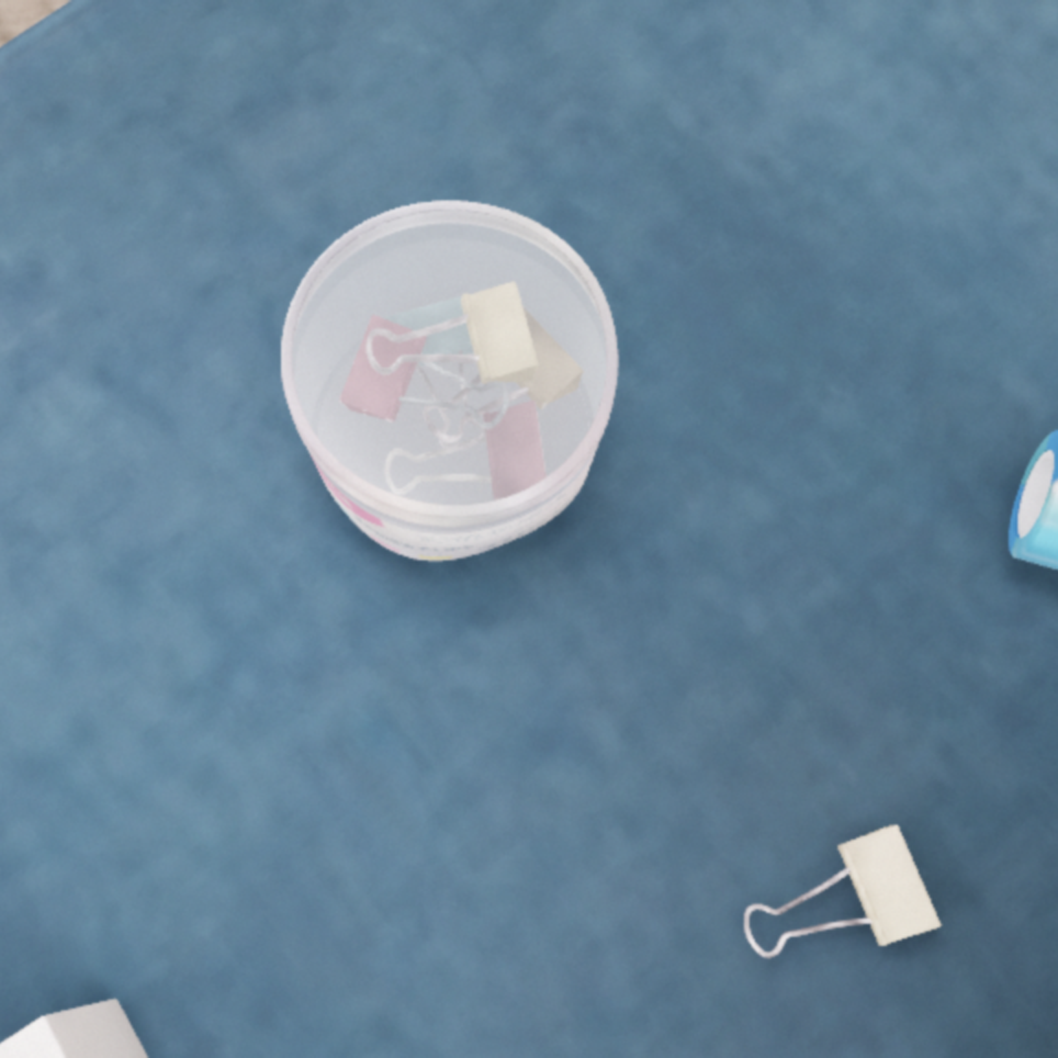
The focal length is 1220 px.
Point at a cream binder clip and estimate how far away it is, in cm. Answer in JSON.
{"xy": [893, 904], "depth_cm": 36.7}
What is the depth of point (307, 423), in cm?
35.3
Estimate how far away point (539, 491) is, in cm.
34.7
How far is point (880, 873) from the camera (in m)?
0.369
